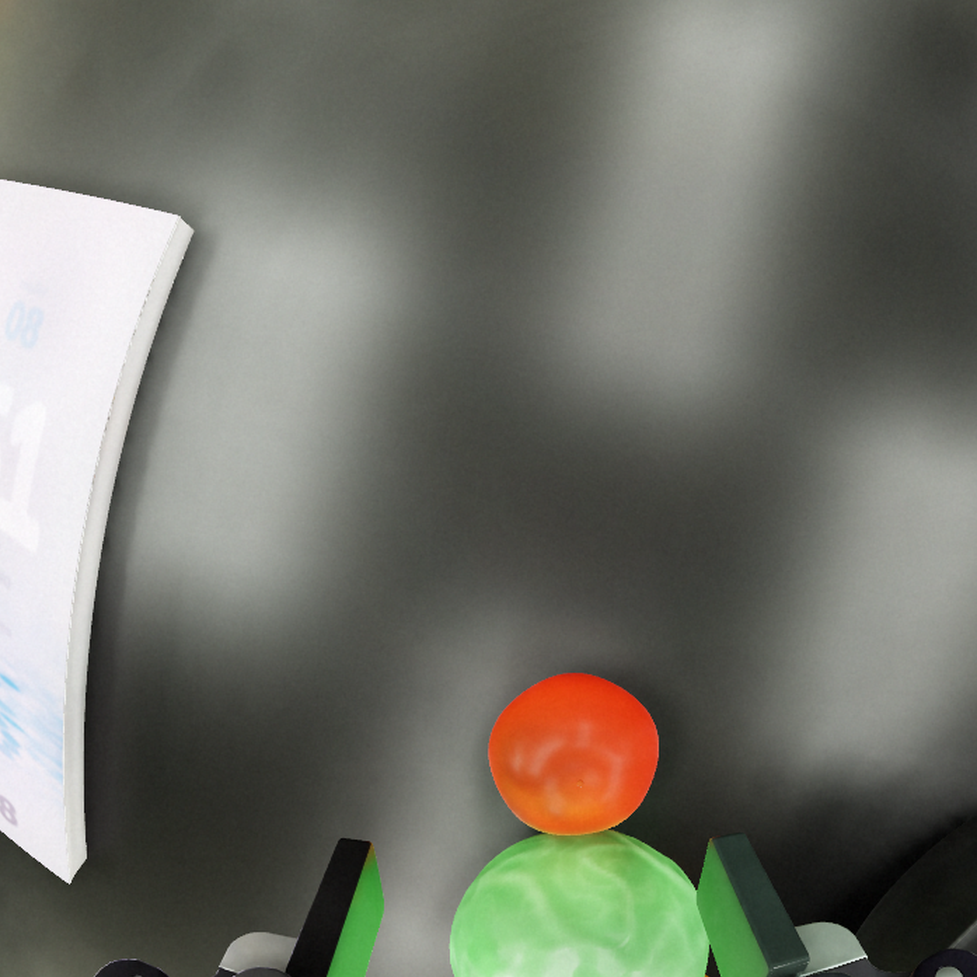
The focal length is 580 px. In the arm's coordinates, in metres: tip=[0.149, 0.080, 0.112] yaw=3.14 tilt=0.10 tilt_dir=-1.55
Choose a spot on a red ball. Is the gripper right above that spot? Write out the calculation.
Red ball: pixel (597, 777)
Going straight down, the gripper lands at: (539, 793)
Offset right in the picture: about 0.015 m
Offset up in the picture: about 0.004 m
Picture right, in the arm's axes = (cos(yaw), sin(yaw)) = (cos(3.14), sin(3.14)) = (-1.000, 0.002)
Picture up, in the arm's axes = (-sin(yaw), cos(yaw)) = (-0.002, -1.000)
Move = offset right * picture right + offset up * picture up = 0.015 * (-1.000, 0.002) + 0.004 * (-0.002, -1.000) = (-0.015, -0.004) m
New position = tip + move = (0.149, 0.080) + (-0.015, -0.004) = (0.134, 0.076) m
Length of the move = sqrt((-0.015)^2 + (-0.004)^2) = 0.016 m
Lined up (within 0.02 m)? 0.016 < 0.02, so yes
